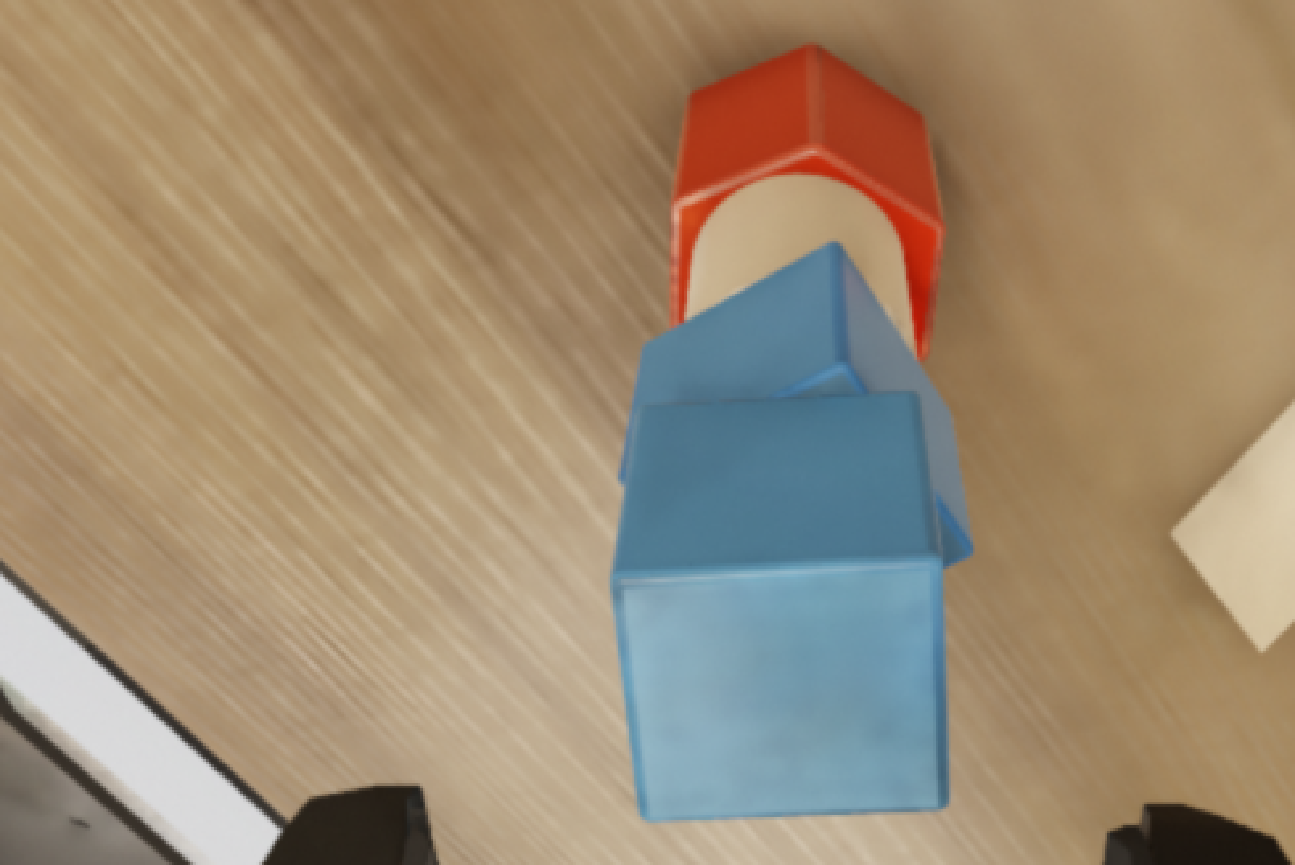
* **true width of the blue cube at <788, 607>:** 2.9 centimeters
* **depth reading for the blue cube at <788, 607>:** 14.5 centimeters
